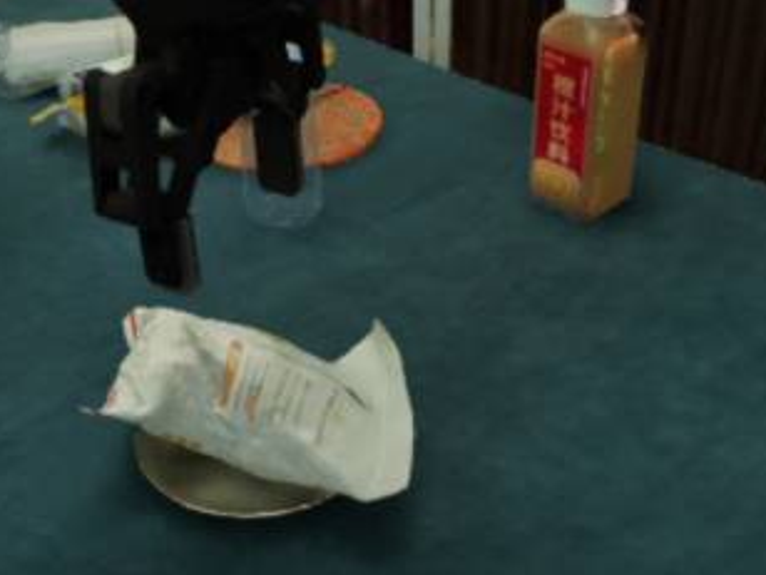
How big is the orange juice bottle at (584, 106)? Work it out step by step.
Real span ~ 13.9 cm
Edges: (572, 218), (595, 17)
Span in the image = sqrt((595 - 572)**2 + (218 - 17)**2) = 202 px
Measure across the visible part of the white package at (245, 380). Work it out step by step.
Real span ~ 15.2 cm
Edges: (129, 353), (412, 420)
Span in the image = sqrt((412 - 129)**2 + (420 - 353)**2) = 291 px
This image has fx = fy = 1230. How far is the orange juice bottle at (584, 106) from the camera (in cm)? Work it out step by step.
Distance from the camera = focal length * real span / span in the image = 1230 * 13.9 / 202 = 84.6 cm
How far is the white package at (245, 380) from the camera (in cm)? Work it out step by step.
Distance from the camera = focal length * real span / span in the image = 1230 * 15.2 / 291 = 64.2 cm
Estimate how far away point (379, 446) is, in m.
0.621
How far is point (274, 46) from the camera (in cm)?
51.5
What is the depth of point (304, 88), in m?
0.574
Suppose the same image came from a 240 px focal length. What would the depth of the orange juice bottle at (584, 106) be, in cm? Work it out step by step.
Distance from the camera = focal length * real span / span in the image = 240 * 13.9 / 202 = 16.5 cm
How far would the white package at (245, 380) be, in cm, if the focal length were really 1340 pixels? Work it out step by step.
Distance from the camera = focal length * real span / span in the image = 1340 * 15.2 / 291 = 70.0 cm
